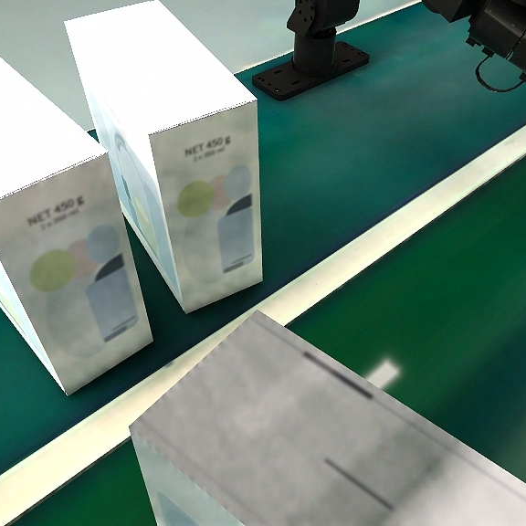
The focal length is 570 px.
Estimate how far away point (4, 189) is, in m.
0.339
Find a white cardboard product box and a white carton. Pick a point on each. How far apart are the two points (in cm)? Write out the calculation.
White cardboard product box: at (174, 111), depth ≈ 40.9 cm
White carton: at (34, 188), depth ≈ 34.7 cm
Offset in the image plane ≈ 9.7 cm
Depth offset = 40.9 − 34.7 = 6.2 cm
Total distance = √(offset in the image plane² + depth offset²) = √(9.7² + 6.2²) = 11.5 cm
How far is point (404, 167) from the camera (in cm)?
73.5
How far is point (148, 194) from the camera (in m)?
0.475
